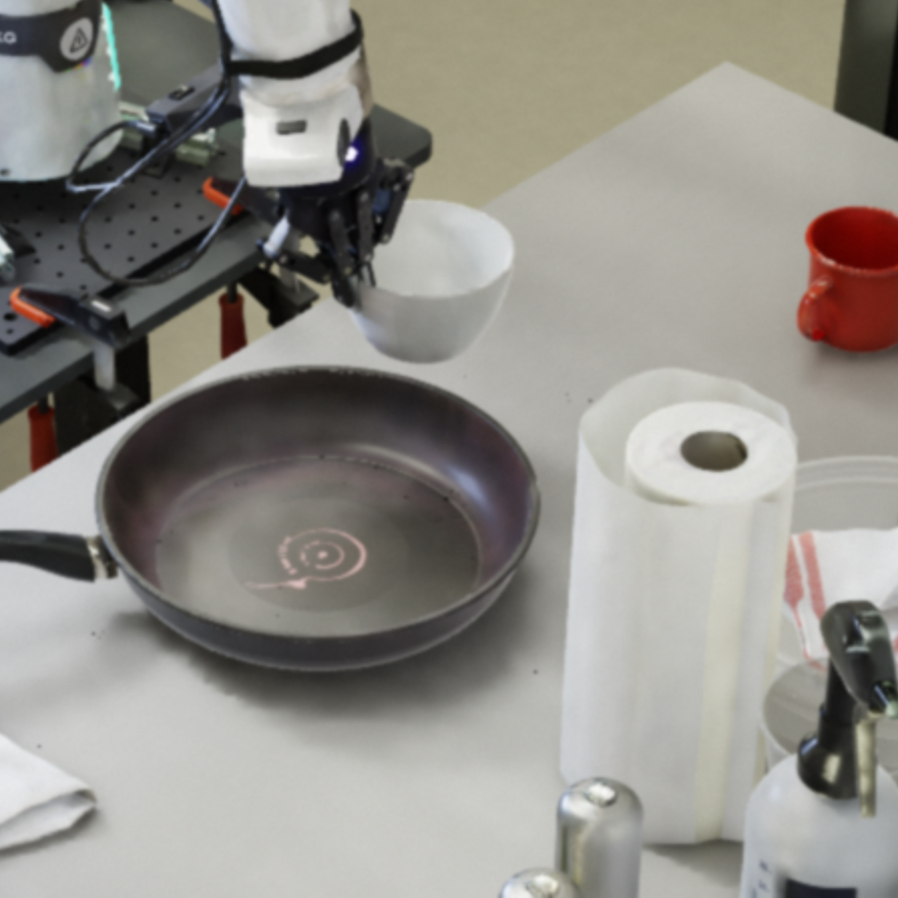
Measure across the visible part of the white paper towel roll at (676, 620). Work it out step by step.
Physical size ≈ 30.8 cm
Opposite edges: (663, 843), (692, 371)
Size in the image = √((692 − 663)² + (843 − 371)²) = 473 px
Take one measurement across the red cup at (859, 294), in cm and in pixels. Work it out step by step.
Physical size ≈ 11.4 cm
Opposite edges: (853, 351), (869, 207)
Size in the image = √((869 − 853)² + (351 − 207)²) = 145 px
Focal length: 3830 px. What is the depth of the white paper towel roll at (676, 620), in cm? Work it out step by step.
Distance from the camera = focal length × physical size / size in the image = 3830 × 30.8 / 473 = 249.4 cm
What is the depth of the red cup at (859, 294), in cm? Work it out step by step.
Distance from the camera = focal length × physical size / size in the image = 3830 × 11.4 / 145 = 301.1 cm
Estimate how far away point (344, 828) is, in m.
2.498
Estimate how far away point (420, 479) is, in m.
2.796
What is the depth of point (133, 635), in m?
2.657
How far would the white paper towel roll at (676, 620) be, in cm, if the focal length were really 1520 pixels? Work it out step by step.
Distance from the camera = focal length × physical size / size in the image = 1520 × 30.8 / 473 = 99.0 cm
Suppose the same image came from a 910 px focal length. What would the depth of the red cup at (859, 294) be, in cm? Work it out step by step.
Distance from the camera = focal length × physical size / size in the image = 910 × 11.4 / 145 = 71.5 cm
